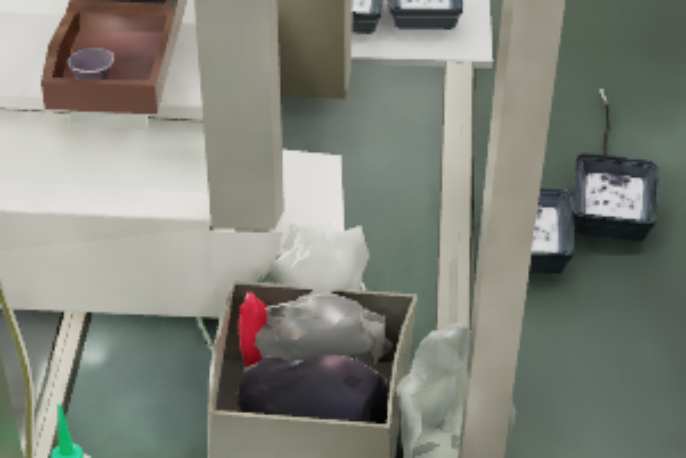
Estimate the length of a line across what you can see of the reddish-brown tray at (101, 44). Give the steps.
True span ≈ 13.6 cm
Edges: (54, 33), (170, 62)
Apparent span = √((170 − 54)² + (62 − 33)²) = 120 px
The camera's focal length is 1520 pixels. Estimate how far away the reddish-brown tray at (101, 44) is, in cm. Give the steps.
Depth = focal length × true span / apparent span = 1520 × 13.6 / 120 = 172.3 cm
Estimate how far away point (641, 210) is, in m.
1.908
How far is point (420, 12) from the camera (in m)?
2.132
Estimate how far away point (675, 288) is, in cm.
185.3
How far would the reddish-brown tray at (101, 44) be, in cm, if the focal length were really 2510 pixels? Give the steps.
Depth = focal length × true span / apparent span = 2510 × 13.6 / 120 = 284.5 cm
